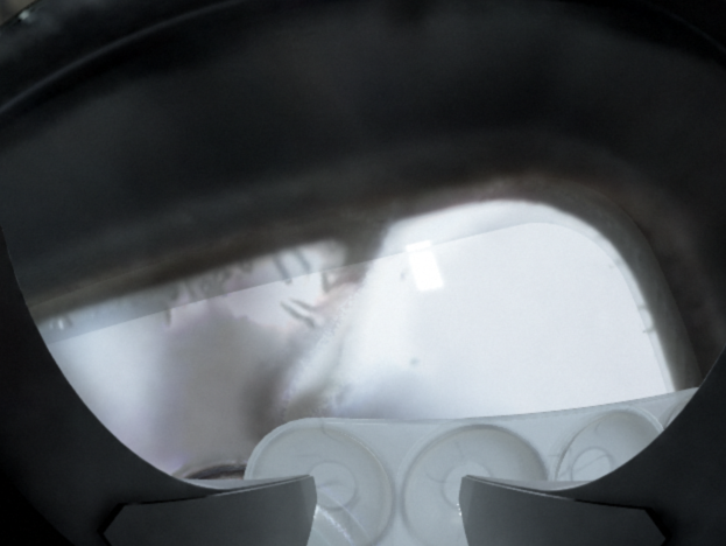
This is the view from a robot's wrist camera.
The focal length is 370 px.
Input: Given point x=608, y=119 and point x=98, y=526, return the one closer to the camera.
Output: Point x=98, y=526
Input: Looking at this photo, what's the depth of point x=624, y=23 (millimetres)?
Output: 89 mm
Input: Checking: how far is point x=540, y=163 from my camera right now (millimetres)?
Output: 156 mm
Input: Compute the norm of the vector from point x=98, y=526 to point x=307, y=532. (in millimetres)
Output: 84 mm
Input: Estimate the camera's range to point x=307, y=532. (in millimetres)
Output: 91 mm
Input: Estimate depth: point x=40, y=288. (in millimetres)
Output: 139 mm
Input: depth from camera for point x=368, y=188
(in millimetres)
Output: 149 mm
